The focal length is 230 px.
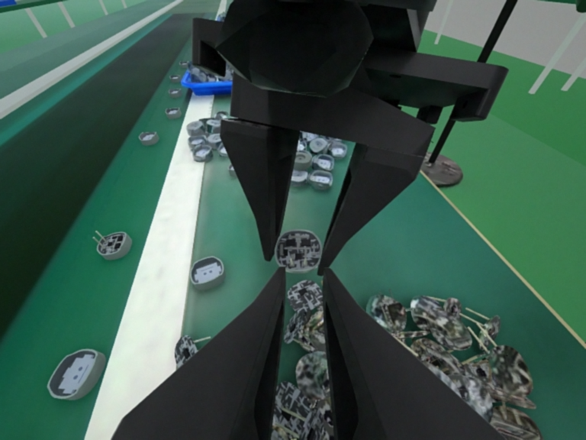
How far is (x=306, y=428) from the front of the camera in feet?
0.385

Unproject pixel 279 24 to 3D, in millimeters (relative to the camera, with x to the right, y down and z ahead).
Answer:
(-1, -19, 23)

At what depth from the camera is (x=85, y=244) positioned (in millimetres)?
247

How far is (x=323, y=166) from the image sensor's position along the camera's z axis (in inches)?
12.13

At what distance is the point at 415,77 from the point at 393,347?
7.7 cm

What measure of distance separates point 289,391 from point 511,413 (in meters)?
0.139

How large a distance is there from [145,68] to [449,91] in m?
0.887

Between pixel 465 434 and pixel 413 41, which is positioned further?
pixel 413 41

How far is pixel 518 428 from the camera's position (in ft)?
0.398

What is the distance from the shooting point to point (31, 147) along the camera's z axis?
385 mm

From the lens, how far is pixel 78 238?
0.826ft

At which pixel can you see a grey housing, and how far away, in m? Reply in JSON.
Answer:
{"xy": [206, 274], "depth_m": 0.205}

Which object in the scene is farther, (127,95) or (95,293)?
(127,95)

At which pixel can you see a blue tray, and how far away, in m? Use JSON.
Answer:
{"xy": [221, 88], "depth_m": 0.500}

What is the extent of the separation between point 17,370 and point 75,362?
0.046 meters

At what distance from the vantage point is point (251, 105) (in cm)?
8.0

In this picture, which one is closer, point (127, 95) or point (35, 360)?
point (35, 360)

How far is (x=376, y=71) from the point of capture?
0.072 m

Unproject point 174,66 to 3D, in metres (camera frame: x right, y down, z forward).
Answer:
(-0.362, -0.469, 0.703)
